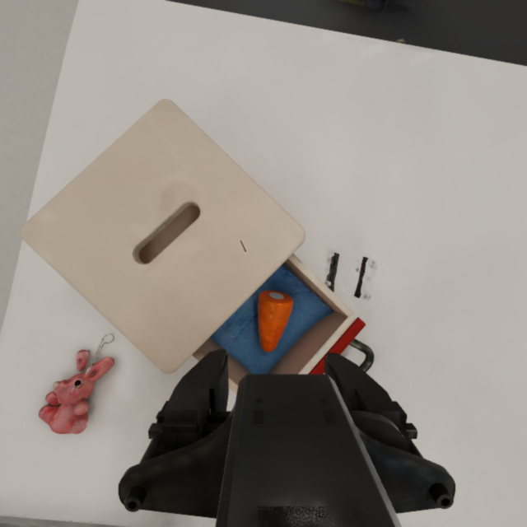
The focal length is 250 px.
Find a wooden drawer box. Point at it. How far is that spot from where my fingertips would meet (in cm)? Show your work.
Where the fingertips would meet: at (276, 373), depth ≈ 14.0 cm
Wooden drawer box: at (148, 202), depth ≈ 18.7 cm
Forward = object depth - fingertip depth = 18.7 - 14.0 = 4.7 cm
Right of the fingertips ≈ -9.3 cm
Down from the fingertips ≈ -10.7 cm
Total distance = sqrt(forward^2 + right^2 + down^2) = sqrt(4.7^2 + (-9.3)^2 + (-10.7)^2) = 14.9 cm
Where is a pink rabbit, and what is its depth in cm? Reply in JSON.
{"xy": [58, 419], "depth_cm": 25.5}
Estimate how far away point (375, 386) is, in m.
0.11
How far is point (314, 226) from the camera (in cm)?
30.7
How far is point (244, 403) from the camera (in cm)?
6.2
